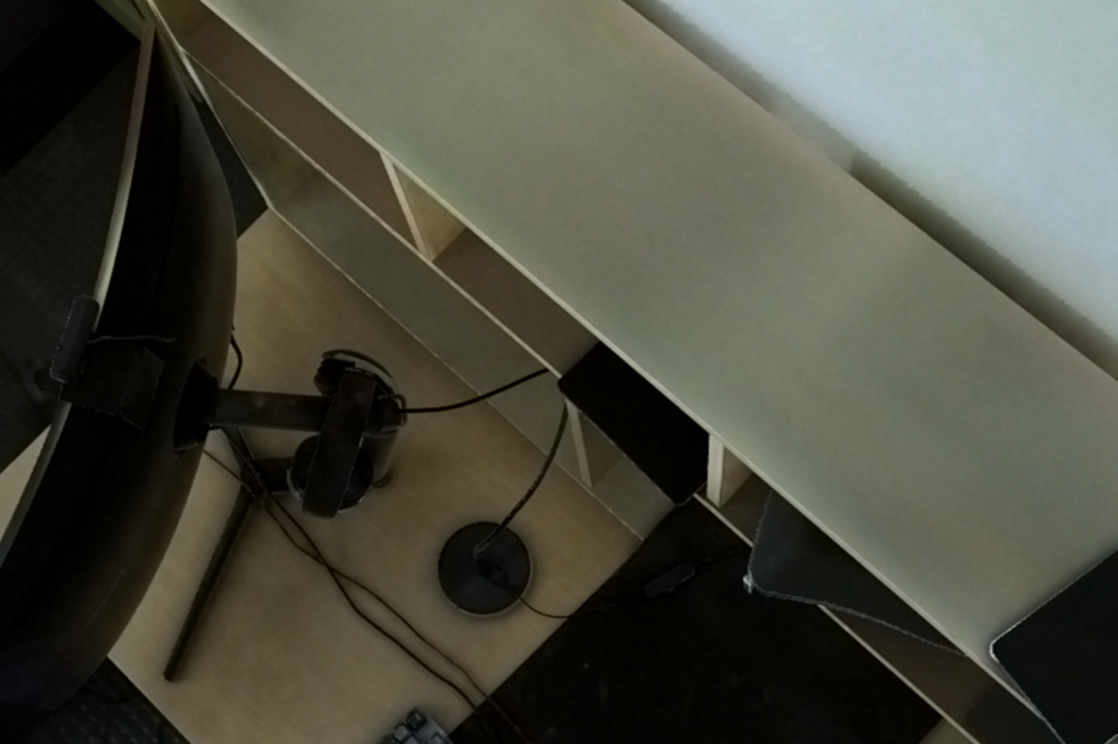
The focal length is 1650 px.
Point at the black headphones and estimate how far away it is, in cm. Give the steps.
Location: (338, 470)
Opposite edges: (318, 518), (365, 355)
Span in pixels = √((365 − 318)² + (518 − 355)²) = 170 px
True span ≈ 20.0 cm
Distance from the camera = focal length × true span ÷ span in pixels = 1650 × 20.0 ÷ 170 = 194.1 cm
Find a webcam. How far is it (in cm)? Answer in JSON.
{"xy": [122, 384], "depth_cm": 167.7}
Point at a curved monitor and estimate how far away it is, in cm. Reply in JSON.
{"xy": [51, 577], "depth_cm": 166.1}
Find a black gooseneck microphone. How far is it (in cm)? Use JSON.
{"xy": [458, 570], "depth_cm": 210.2}
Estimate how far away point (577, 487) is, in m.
2.141
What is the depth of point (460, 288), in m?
1.723
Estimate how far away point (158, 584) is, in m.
2.162
